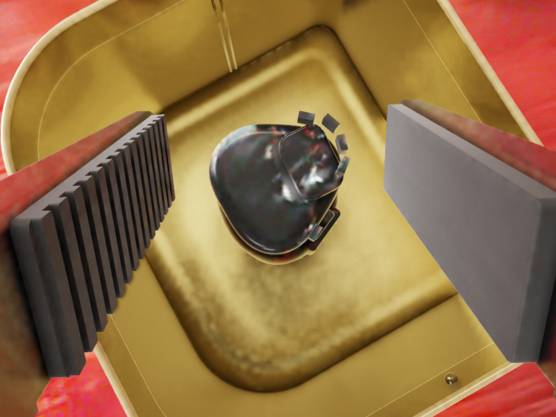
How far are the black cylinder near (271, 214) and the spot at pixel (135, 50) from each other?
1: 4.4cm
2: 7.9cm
2
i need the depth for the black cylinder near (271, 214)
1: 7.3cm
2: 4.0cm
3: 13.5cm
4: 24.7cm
3
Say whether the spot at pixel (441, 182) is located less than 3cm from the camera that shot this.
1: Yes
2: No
2
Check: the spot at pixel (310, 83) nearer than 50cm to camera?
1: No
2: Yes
2
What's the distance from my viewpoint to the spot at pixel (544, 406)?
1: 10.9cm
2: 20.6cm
2
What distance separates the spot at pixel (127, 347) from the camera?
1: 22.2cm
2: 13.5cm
2
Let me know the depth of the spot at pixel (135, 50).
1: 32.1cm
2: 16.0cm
2
